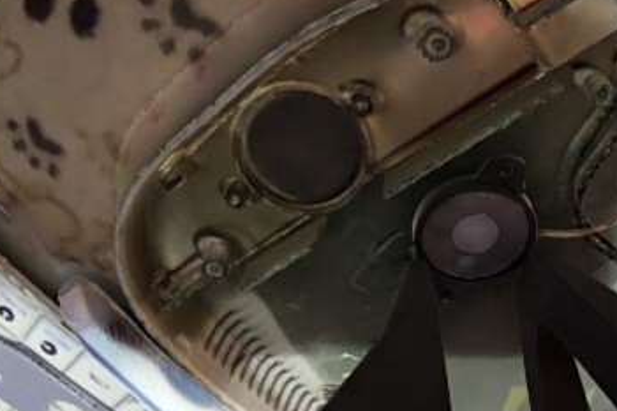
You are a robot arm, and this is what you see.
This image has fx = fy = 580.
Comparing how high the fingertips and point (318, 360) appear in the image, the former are higher.
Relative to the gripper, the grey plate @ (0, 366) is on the left.
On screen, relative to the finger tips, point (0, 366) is lower.
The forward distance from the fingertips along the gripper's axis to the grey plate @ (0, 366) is 0.6cm.
